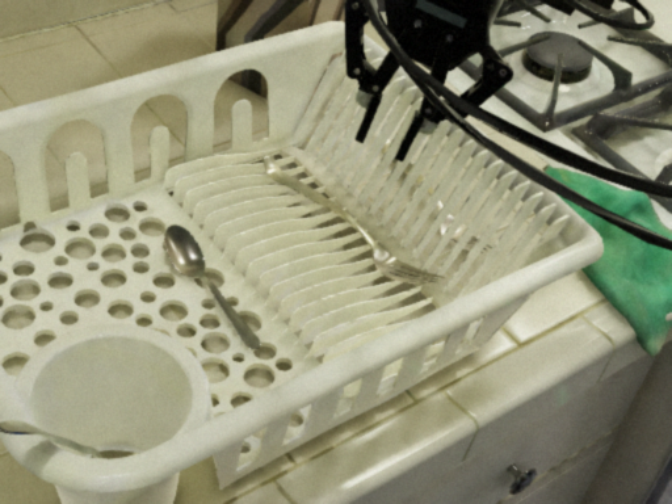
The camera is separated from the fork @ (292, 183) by 89.5cm.
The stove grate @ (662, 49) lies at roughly 117.2cm from the camera.
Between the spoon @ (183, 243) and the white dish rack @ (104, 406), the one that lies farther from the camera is the spoon.
